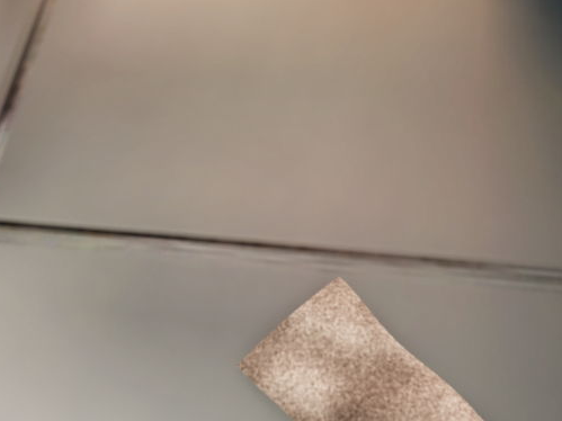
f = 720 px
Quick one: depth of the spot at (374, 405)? 27.7cm
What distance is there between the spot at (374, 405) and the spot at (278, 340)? 4.6cm
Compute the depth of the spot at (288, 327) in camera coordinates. 29.5cm
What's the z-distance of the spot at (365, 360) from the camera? 28.6cm
